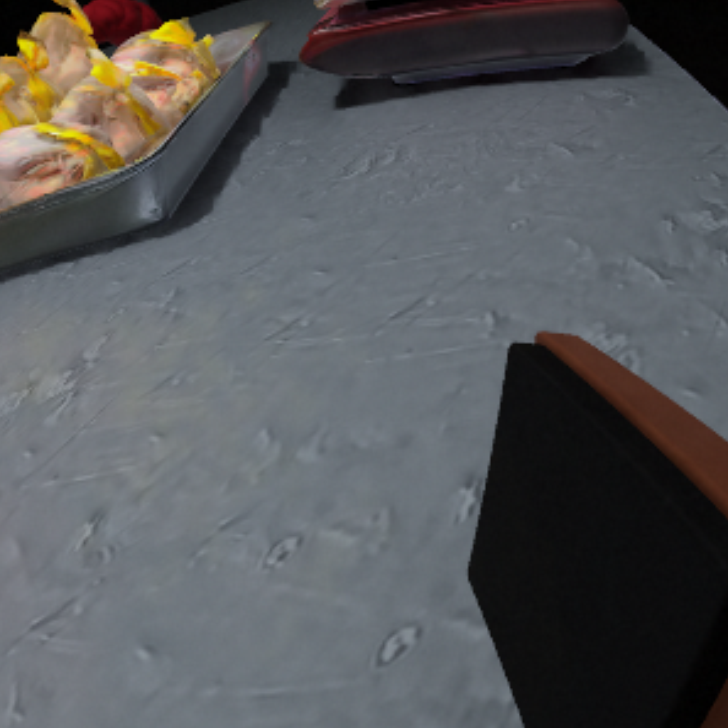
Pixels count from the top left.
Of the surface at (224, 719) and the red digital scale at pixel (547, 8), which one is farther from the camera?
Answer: the red digital scale at pixel (547, 8)
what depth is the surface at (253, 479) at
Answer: 27.9 cm
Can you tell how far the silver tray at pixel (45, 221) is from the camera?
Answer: 50.1 cm
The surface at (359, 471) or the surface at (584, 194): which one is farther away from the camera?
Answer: the surface at (584, 194)
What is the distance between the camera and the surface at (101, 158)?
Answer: 48.3 cm
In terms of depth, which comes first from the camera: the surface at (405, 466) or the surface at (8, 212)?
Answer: the surface at (405, 466)
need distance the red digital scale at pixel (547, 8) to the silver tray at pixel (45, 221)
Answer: 44.7 cm
